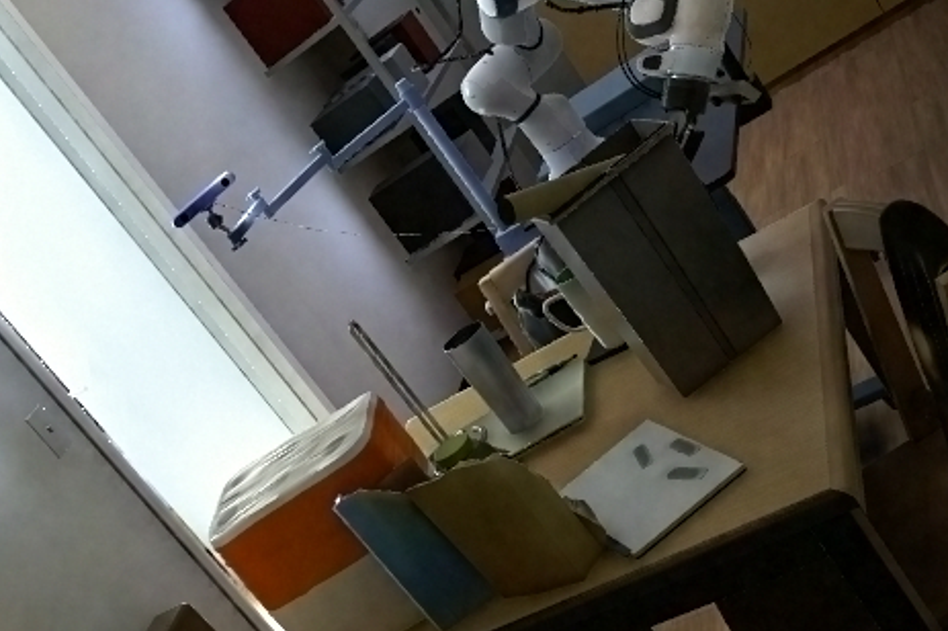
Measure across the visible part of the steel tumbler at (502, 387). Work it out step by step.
Real size: about 20.3 cm
Edge pixels: (458, 331), (531, 425)
Apparent size = sqrt((531 - 458)^2 + (425 - 331)^2) = 119 px
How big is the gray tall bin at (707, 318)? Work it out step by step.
Real size: about 38.1 cm
Edge pixels: (587, 153), (741, 354)
Apparent size = sqrt((741 - 587)^2 + (354 - 153)^2) = 253 px
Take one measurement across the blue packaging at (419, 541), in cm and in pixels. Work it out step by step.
Real size: about 9.6 cm
Edge pixels: (387, 570), (437, 526)
Apparent size = sqrt((437 - 387)^2 + (570 - 526)^2) = 67 px
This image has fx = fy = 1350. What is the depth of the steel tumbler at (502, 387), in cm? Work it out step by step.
Distance from the camera = focal length * real size / apparent size = 1350 * 20.3 / 119 = 230.3 cm
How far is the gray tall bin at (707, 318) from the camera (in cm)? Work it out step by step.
Distance from the camera = focal length * real size / apparent size = 1350 * 38.1 / 253 = 203.3 cm
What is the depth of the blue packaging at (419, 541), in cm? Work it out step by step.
Distance from the camera = focal length * real size / apparent size = 1350 * 9.6 / 67 = 193.4 cm
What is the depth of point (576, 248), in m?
1.948
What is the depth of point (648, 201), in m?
1.946
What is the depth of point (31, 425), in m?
3.036
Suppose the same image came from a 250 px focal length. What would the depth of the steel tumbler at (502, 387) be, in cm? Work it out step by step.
Distance from the camera = focal length * real size / apparent size = 250 * 20.3 / 119 = 42.6 cm
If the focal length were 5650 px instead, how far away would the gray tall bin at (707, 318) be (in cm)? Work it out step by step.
Distance from the camera = focal length * real size / apparent size = 5650 * 38.1 / 253 = 850.8 cm
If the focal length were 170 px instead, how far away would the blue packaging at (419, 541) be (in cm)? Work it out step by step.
Distance from the camera = focal length * real size / apparent size = 170 * 9.6 / 67 = 24.4 cm
